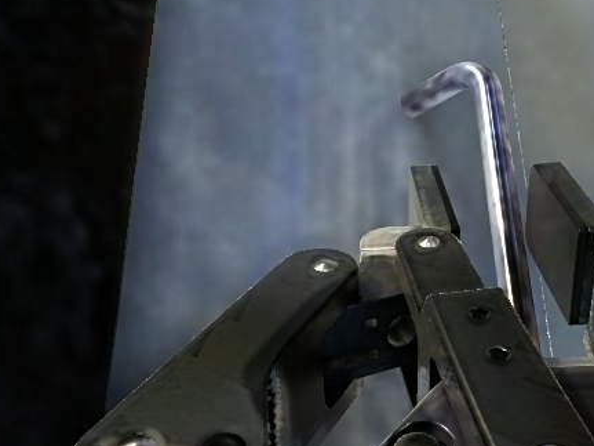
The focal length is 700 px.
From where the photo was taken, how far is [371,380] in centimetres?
16.4

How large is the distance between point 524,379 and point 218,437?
37 mm

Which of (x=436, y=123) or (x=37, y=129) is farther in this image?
(x=436, y=123)

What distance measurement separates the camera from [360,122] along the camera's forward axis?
0.642ft

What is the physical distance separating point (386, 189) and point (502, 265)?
0.136 feet

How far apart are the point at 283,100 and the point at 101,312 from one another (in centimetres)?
8.4

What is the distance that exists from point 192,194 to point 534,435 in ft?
0.301

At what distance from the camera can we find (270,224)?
0.522ft

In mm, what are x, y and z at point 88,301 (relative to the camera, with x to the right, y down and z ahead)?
(-32, 12, 110)

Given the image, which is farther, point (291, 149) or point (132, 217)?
point (291, 149)

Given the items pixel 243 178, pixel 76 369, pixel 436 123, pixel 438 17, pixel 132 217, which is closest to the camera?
pixel 76 369

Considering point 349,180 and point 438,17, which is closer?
point 349,180

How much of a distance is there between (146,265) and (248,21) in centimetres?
7.5

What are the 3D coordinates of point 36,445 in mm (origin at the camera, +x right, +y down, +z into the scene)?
(-36, 31, 98)

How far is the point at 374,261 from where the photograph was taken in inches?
5.07

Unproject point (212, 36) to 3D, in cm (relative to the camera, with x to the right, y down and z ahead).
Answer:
(-2.0, -4.4, 16.7)

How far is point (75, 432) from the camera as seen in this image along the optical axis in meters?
0.102

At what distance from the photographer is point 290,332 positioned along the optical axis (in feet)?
0.333

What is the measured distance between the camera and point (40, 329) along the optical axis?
0.104 meters

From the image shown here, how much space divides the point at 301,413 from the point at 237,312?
18 millimetres

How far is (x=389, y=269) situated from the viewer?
12.6cm

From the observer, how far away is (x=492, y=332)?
0.298ft

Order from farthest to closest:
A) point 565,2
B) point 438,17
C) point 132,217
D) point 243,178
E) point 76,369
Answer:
point 565,2, point 438,17, point 243,178, point 132,217, point 76,369
